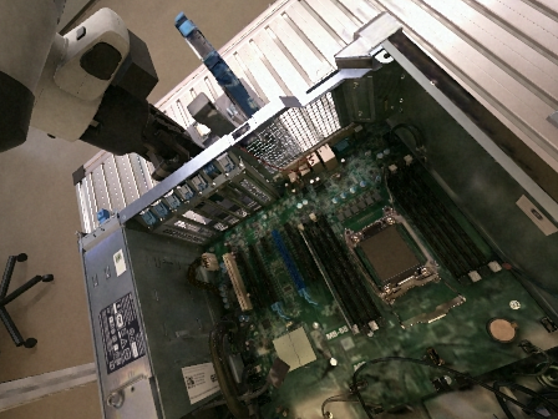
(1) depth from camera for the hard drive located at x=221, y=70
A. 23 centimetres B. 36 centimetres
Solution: B. 36 centimetres
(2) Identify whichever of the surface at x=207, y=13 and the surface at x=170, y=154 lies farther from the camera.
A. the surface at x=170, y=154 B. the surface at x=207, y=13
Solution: B. the surface at x=207, y=13
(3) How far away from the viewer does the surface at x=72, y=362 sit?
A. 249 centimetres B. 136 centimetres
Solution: B. 136 centimetres
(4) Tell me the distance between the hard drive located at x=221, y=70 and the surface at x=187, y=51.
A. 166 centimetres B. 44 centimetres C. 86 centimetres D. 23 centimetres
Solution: A. 166 centimetres
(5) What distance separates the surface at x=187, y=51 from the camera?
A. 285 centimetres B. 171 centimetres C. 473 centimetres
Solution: B. 171 centimetres
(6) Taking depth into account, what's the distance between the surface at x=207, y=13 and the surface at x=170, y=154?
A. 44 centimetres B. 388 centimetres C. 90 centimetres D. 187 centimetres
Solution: D. 187 centimetres
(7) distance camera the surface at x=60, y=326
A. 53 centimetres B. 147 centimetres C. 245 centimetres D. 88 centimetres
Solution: B. 147 centimetres
